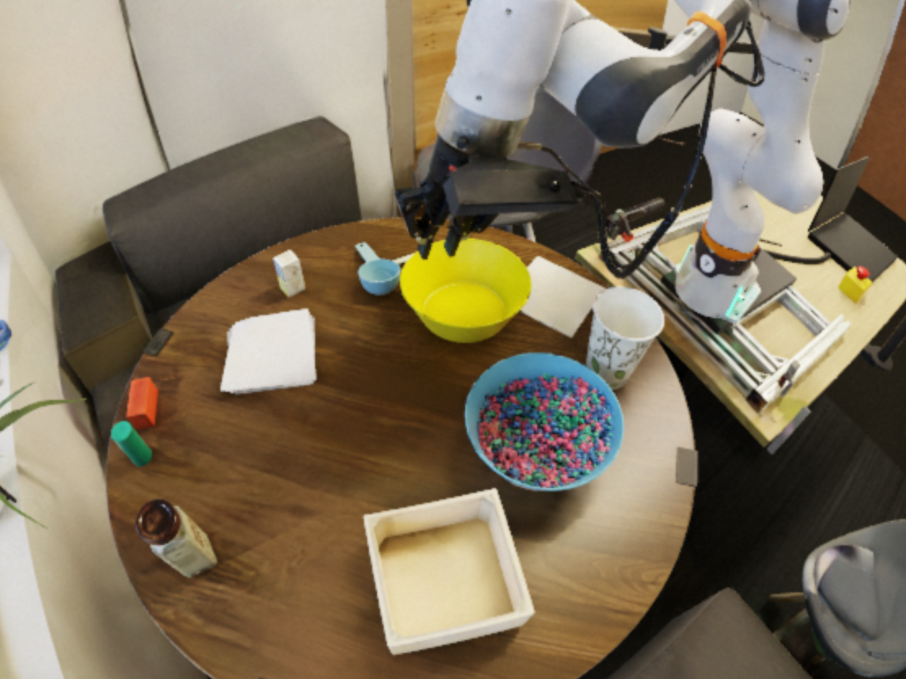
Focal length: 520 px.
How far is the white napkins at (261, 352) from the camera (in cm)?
71.3
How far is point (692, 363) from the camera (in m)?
0.95
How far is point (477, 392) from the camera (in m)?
0.58
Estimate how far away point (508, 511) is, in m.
0.55
